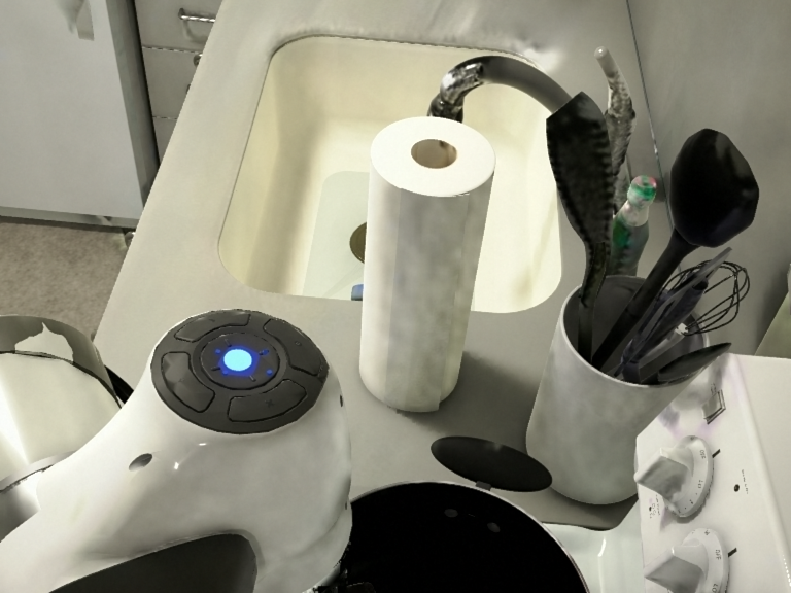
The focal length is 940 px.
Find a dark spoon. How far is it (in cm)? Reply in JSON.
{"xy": [695, 358], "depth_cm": 68.6}
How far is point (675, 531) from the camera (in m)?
0.649
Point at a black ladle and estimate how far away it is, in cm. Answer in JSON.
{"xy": [720, 207], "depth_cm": 69.5}
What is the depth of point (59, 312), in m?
2.183
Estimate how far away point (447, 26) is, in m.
1.409
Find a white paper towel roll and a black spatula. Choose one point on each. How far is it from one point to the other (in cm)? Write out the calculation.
White paper towel roll: pixel (422, 309), depth ≈ 81.6 cm
Black spatula: pixel (588, 204), depth ≈ 77.8 cm
Difference in the image plane ≈ 16.2 cm
Depth difference = 81.6 − 77.8 = 3.8 cm
Distance = √(difference in the image plane² + depth difference²) = √(16.2² + 3.8²) = 16.6 cm
